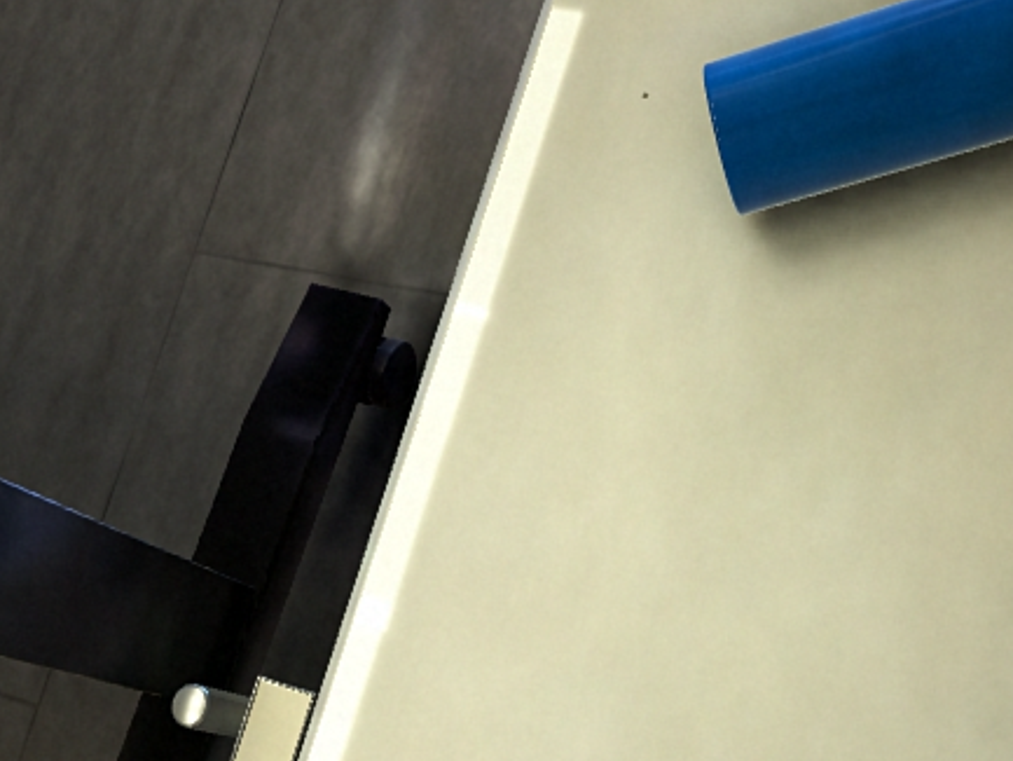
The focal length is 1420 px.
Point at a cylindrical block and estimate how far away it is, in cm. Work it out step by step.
Position in the image: (993, 59)
Endpoints: (866, 12), (911, 168)
Size in the image = sqrt((911 - 866)**2 + (168 - 12)**2) = 162 px
Physical size ~ 2.9 cm
Depth = focal length * physical size / size in the image = 1420 * 2.9 / 162 = 25.4 cm
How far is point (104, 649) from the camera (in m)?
0.953
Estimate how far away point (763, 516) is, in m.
0.274
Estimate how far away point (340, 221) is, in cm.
134.8
